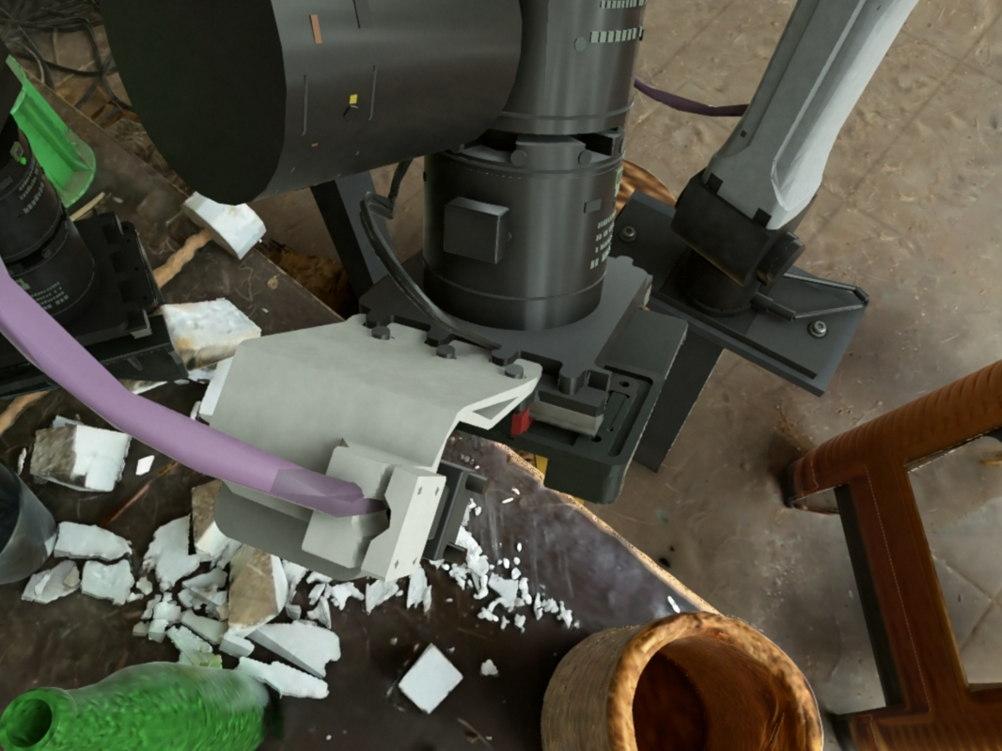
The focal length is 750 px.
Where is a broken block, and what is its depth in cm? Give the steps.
Pixel: (57, 457)
Edge pixels: (72, 487), (84, 425)
Size in the image = sqrt((84 - 72)^2 + (487 - 425)^2) = 63 px
True size: about 4.8 cm
Depth = focal length * true size / size in the image = 750 * 4.8 / 63 = 57.1 cm
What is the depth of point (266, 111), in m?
0.122
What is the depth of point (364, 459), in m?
0.136
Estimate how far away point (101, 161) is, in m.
0.699
